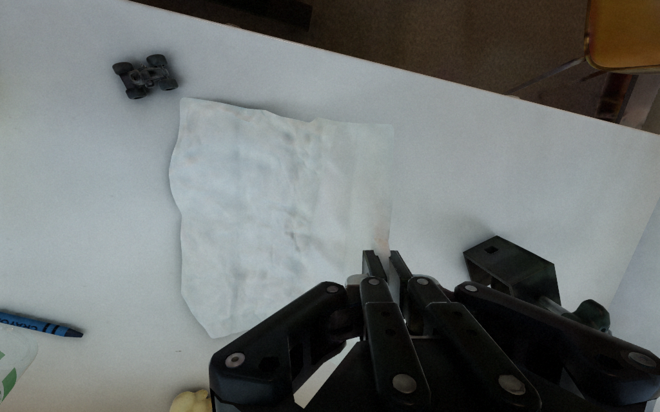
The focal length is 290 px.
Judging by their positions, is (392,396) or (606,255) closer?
(392,396)

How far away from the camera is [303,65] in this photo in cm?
24.4

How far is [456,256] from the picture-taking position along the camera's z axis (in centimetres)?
32.6

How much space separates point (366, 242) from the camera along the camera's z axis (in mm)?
182

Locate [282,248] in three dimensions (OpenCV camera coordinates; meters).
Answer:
(-0.043, 0.038, 0.259)

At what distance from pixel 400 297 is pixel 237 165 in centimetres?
17.9

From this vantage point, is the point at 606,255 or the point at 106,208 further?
the point at 606,255

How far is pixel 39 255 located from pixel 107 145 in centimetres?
11.4

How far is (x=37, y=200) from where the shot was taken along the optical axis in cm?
23.5

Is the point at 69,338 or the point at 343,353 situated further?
the point at 69,338

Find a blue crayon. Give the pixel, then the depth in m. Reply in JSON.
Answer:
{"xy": [7, 318], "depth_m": 0.248}

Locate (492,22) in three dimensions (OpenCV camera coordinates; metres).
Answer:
(0.631, -0.714, 1.119)

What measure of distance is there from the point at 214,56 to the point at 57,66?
0.11 m

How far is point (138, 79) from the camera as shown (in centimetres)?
21.1

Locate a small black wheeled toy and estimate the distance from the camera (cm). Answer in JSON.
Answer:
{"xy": [156, 68], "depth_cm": 21.6}

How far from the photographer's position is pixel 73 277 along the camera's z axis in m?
0.26

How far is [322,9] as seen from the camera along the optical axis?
99.9 centimetres

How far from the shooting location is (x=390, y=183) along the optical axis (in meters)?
0.16

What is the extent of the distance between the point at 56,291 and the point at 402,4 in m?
1.24
